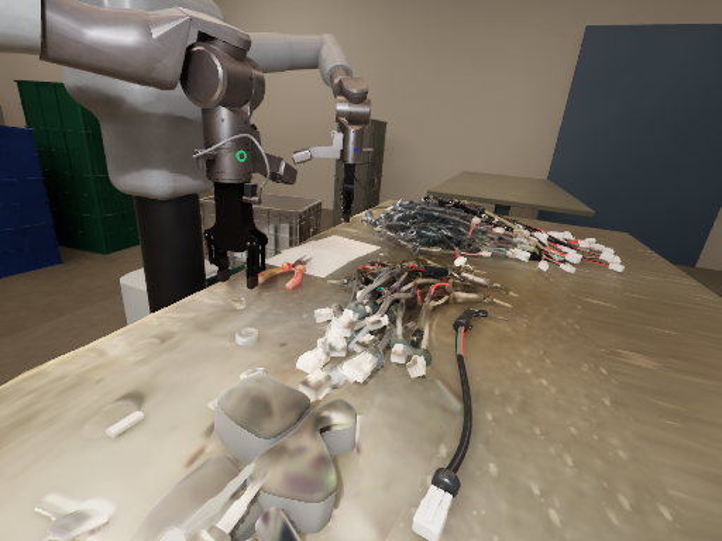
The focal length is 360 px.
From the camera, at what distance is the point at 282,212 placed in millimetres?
1782

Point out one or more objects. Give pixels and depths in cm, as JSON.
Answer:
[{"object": "red handled pliers", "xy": [261, 278], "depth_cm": 62.5}, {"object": "black cable", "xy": [444, 489], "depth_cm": 26.6}, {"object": "white paper sheets", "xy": [333, 258], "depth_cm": 78.5}]

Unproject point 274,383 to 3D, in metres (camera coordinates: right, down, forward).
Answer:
(-0.076, 0.099, 0.312)

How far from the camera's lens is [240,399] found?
29.2 centimetres

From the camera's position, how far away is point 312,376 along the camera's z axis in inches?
14.02

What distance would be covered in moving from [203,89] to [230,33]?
67 mm

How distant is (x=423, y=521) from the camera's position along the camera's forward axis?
0.243 metres

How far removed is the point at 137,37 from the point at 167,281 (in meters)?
0.554

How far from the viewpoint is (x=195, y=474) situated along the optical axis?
25.3 centimetres

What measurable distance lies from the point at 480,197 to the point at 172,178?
1.633m

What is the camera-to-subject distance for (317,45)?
3.257 feet

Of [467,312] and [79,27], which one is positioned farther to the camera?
[467,312]

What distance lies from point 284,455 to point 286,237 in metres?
1.648

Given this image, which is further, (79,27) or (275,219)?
(275,219)

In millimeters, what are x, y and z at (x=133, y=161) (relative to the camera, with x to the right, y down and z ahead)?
(-432, -207, 678)

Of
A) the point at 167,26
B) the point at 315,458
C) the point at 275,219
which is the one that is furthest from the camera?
the point at 275,219

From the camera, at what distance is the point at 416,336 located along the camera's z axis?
1.544 ft

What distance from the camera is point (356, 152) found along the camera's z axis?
0.872 m
